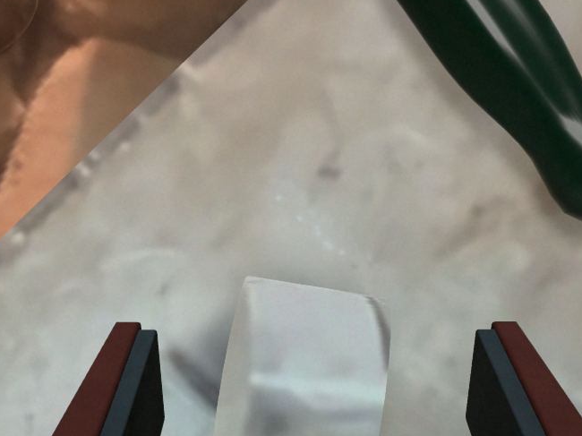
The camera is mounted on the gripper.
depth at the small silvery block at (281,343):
0.151 metres
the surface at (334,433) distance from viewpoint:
0.148 metres
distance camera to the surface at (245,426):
0.149 metres
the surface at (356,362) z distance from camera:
0.150 metres
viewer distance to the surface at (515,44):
0.177 metres
